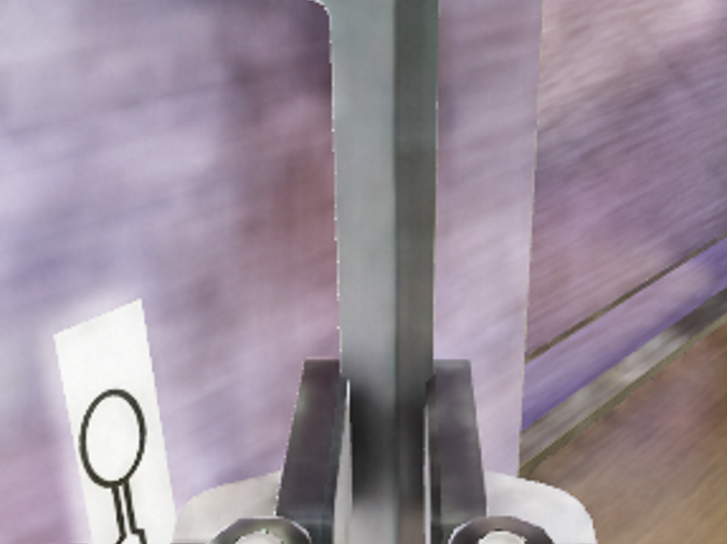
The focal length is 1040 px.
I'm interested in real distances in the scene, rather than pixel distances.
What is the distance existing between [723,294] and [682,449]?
0.721ft

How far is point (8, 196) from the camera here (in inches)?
5.09

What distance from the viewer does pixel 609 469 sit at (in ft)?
1.95

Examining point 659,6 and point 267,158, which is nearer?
point 267,158

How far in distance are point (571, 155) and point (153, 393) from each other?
1.525 ft

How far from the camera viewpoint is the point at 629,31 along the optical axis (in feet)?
1.94

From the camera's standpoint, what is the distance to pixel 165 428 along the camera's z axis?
0.16 m

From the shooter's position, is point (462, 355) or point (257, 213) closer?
point (257, 213)

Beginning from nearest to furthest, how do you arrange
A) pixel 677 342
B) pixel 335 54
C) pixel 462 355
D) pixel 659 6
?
pixel 335 54 < pixel 462 355 < pixel 659 6 < pixel 677 342

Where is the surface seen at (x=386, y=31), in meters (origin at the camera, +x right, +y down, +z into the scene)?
(0.003, -0.028, 0.119)

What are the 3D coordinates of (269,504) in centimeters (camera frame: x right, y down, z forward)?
(-1.1, 2.8, 12.6)

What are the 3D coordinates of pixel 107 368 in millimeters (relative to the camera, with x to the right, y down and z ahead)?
(-35, 13, 145)

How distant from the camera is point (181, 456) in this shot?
164mm

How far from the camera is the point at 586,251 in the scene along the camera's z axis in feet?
2.07

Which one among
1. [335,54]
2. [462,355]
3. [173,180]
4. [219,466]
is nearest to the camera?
[335,54]

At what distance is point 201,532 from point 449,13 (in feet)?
0.33

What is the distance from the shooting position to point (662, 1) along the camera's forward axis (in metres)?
0.61

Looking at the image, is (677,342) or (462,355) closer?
(462,355)

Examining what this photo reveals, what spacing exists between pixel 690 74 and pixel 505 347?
495 mm

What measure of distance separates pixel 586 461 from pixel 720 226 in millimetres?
264

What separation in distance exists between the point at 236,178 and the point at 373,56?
4.1 cm

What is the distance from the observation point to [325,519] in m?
0.12

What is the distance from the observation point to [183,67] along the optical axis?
14.2 centimetres
